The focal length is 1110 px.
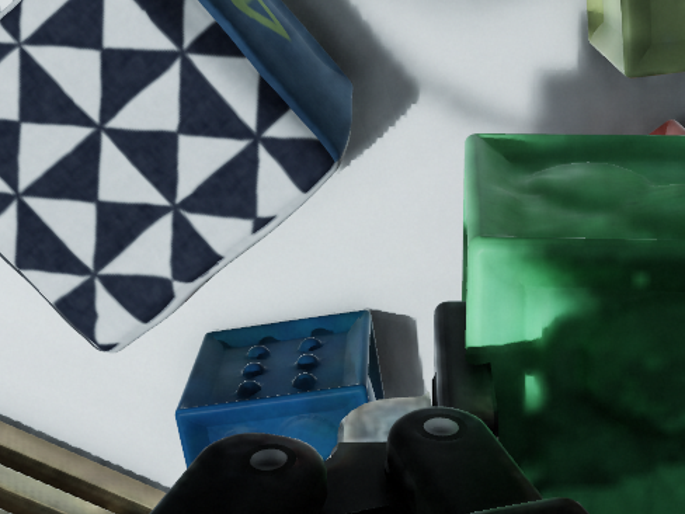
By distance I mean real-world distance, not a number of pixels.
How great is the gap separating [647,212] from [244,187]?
121mm

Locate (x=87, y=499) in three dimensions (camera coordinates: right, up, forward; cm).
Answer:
(-8.3, -7.9, 36.4)

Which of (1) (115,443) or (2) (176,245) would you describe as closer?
(2) (176,245)

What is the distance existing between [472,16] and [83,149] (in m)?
0.125

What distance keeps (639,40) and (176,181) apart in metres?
0.116

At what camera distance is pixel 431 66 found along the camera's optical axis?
12.79 inches

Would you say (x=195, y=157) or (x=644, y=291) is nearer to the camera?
(x=644, y=291)

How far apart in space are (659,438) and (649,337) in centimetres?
1.5

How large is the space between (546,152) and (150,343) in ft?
0.675

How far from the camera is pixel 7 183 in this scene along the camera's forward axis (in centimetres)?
25.5

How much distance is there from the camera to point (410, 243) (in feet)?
1.128

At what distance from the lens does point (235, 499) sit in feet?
0.368

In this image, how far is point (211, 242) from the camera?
261 millimetres

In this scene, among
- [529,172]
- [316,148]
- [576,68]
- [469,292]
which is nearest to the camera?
[469,292]

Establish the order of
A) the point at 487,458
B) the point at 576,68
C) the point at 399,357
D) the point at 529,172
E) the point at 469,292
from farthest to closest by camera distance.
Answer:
the point at 399,357
the point at 576,68
the point at 529,172
the point at 469,292
the point at 487,458

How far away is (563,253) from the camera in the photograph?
0.452ft

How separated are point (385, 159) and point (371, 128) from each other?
10 mm

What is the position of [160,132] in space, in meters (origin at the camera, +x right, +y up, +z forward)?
(-0.041, 0.028, 0.252)

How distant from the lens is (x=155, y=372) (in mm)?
362

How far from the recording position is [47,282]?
0.864 ft

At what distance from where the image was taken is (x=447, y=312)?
159mm

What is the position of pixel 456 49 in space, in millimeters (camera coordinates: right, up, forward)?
(33, 60, 323)

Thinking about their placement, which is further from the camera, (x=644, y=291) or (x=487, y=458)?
(x=644, y=291)
